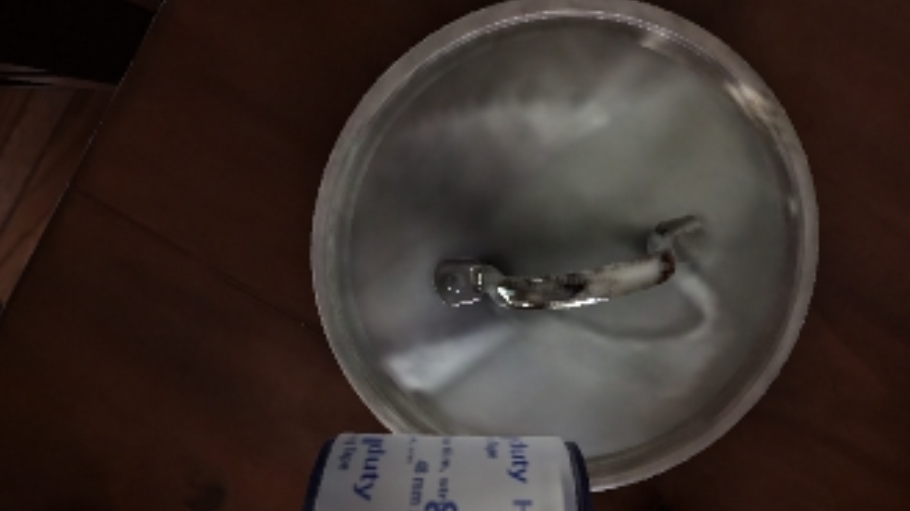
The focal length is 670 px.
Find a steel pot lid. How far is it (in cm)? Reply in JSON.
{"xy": [609, 313], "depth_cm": 25.3}
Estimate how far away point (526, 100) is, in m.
0.24
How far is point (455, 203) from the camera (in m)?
0.25
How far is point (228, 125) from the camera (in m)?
0.28
